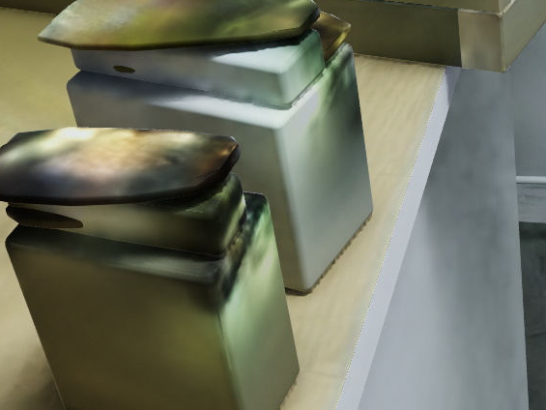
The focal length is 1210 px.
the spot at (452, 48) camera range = 0.719 metres.
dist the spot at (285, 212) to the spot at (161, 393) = 0.106 metres.
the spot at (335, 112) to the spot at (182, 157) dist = 0.136 metres.
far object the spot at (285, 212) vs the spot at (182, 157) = The spot at (285, 212).
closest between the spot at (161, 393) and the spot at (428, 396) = The spot at (161, 393).
